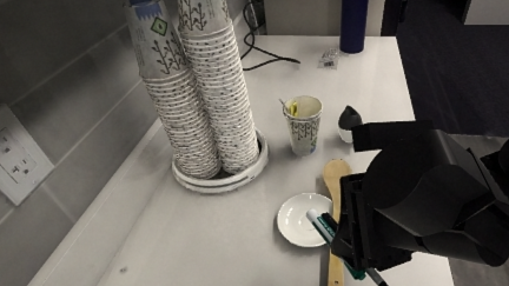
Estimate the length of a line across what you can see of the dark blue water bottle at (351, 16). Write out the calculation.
Real size ~ 8.6 cm
Edges: (340, 16), (366, 17)
Size in pixels = sqrt((366 - 340)**2 + (17 - 16)**2) = 26 px
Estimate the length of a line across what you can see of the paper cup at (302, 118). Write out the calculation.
Real size ~ 14.3 cm
Edges: (302, 95), (302, 156)
Size in pixels = 156 - 95 = 61 px
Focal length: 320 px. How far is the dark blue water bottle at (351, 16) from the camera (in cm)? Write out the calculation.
Distance = focal length * real size / size in pixels = 320 * 8.6 / 26 = 105.8 cm
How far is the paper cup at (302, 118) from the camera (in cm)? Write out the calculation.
Distance = focal length * real size / size in pixels = 320 * 14.3 / 61 = 75.0 cm
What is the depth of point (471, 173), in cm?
20.3
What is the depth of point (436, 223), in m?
0.22
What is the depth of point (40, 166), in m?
0.44
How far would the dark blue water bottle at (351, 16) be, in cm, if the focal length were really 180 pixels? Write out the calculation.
Distance = focal length * real size / size in pixels = 180 * 8.6 / 26 = 59.5 cm
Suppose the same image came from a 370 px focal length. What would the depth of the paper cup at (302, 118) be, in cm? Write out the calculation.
Distance = focal length * real size / size in pixels = 370 * 14.3 / 61 = 86.7 cm
